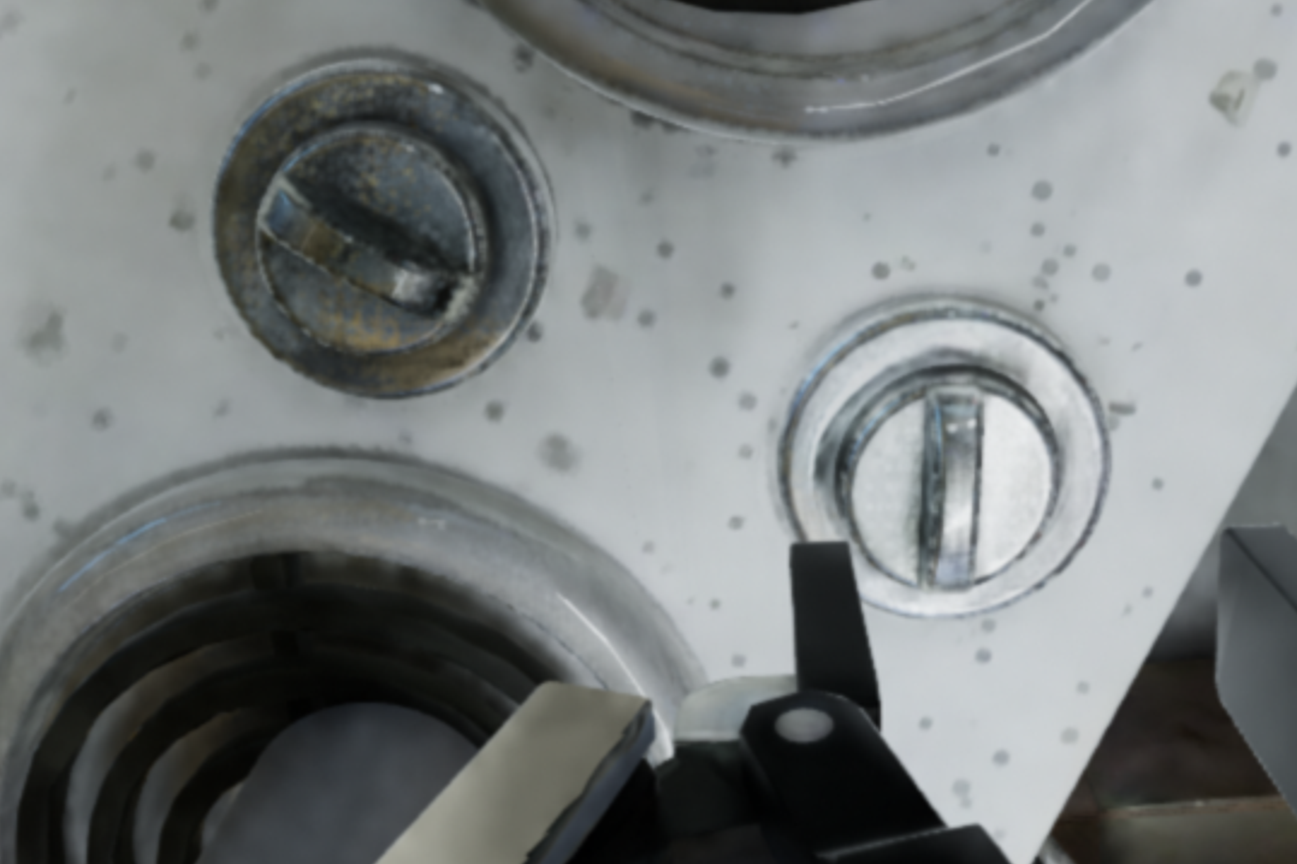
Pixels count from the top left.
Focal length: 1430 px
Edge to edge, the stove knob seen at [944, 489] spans 4 centimetres.
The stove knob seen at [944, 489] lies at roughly 21 centimetres from the camera.
